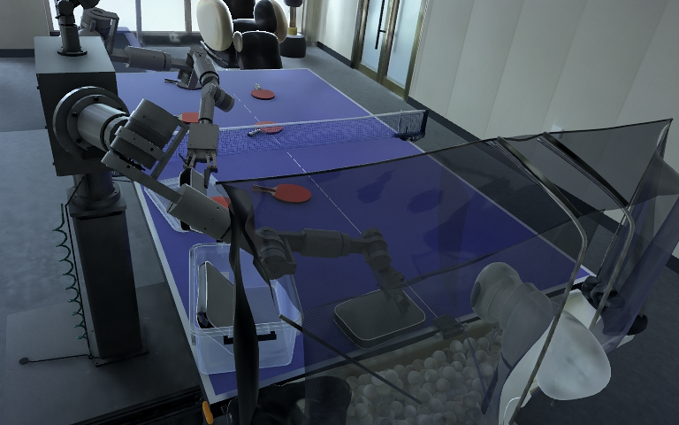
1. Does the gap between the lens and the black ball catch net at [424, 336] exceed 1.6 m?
no
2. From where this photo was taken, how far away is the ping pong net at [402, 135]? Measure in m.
2.92
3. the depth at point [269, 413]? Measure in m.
1.24
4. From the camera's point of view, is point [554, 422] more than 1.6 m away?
yes
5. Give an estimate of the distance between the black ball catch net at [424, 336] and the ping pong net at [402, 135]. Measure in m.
2.10
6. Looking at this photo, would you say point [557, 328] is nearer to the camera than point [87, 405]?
yes
